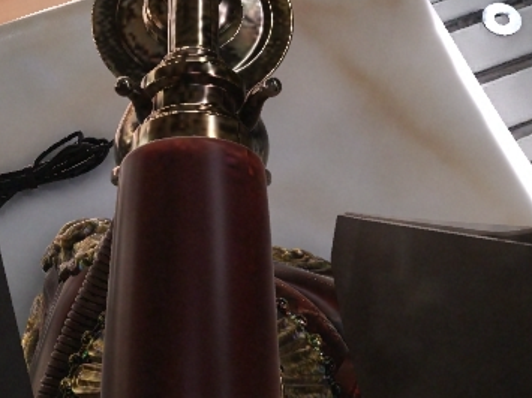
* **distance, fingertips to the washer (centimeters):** 40.8
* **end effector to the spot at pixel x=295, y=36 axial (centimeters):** 31.3
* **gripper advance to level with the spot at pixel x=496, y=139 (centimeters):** 24.9
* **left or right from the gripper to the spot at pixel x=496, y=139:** right
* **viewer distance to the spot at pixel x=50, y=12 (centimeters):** 47.9
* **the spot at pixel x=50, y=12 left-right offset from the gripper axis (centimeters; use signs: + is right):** -8.5
